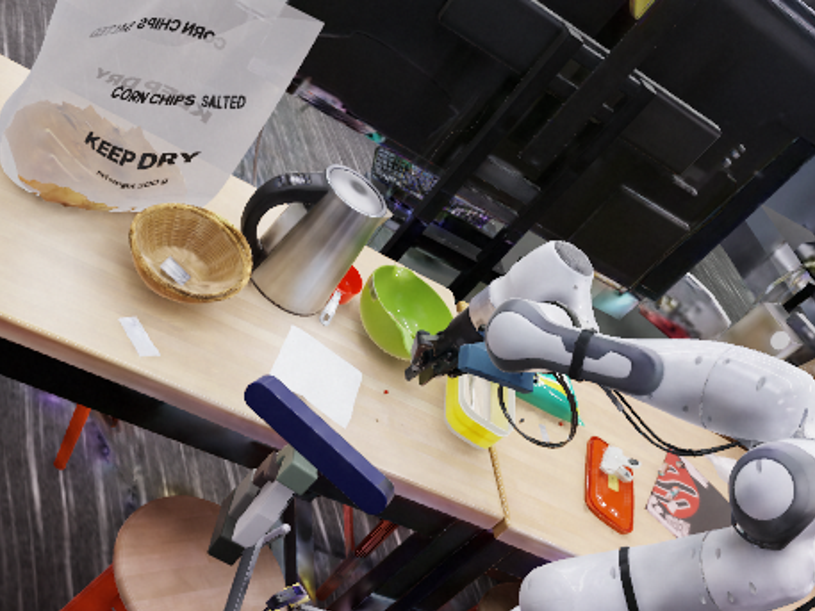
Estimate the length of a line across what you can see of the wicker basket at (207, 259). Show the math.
Physical size ≈ 17.7 cm
Opposite edges: (136, 222), (244, 276)
Size in pixels = √((244 − 136)² + (276 − 222)²) = 121 px
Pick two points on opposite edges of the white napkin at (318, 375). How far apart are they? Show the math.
Physical size ≈ 14.5 cm
Opposite edges: (282, 349), (354, 401)
Size in pixels = √((354 − 282)² + (401 − 349)²) = 89 px
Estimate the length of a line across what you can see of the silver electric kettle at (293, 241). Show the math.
Physical size ≈ 24.6 cm
Opposite edges: (257, 290), (349, 169)
Size in pixels = √((349 − 257)² + (290 − 169)²) = 152 px
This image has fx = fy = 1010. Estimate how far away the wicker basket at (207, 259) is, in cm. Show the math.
Distance = focal length × physical size ÷ size in pixels = 1010 × 17.7 ÷ 121 = 147.7 cm
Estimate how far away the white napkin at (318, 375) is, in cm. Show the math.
Distance = focal length × physical size ÷ size in pixels = 1010 × 14.5 ÷ 89 = 164.6 cm
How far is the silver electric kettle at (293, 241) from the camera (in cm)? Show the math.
Distance = focal length × physical size ÷ size in pixels = 1010 × 24.6 ÷ 152 = 163.5 cm
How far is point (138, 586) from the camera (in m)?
1.558
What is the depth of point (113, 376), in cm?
139.2
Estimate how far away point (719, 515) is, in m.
2.159
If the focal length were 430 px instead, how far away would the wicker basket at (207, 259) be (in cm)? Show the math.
Distance = focal length × physical size ÷ size in pixels = 430 × 17.7 ÷ 121 = 62.9 cm
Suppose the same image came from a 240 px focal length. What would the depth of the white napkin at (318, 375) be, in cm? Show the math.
Distance = focal length × physical size ÷ size in pixels = 240 × 14.5 ÷ 89 = 39.1 cm
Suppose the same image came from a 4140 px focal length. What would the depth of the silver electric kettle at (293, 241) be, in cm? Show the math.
Distance = focal length × physical size ÷ size in pixels = 4140 × 24.6 ÷ 152 = 670.0 cm
